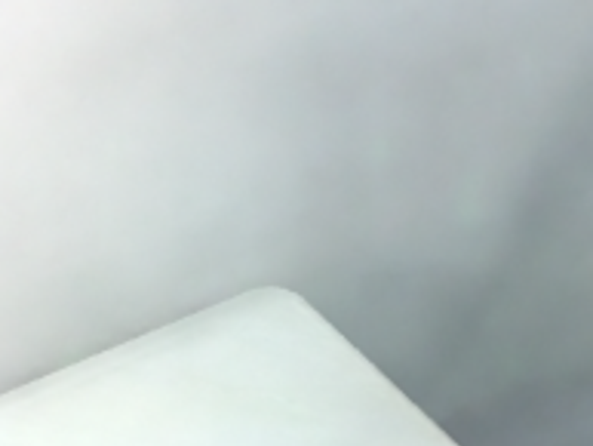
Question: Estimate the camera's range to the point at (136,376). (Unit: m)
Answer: Roughly 4.66 m

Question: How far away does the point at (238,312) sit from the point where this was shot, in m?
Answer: Roughly 4.75 m

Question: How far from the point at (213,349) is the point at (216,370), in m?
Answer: Roughly 0.04 m

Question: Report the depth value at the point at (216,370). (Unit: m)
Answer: Roughly 4.66 m

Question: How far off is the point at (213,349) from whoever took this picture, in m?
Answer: Roughly 4.70 m

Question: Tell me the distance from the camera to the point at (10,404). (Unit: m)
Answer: Roughly 4.62 m

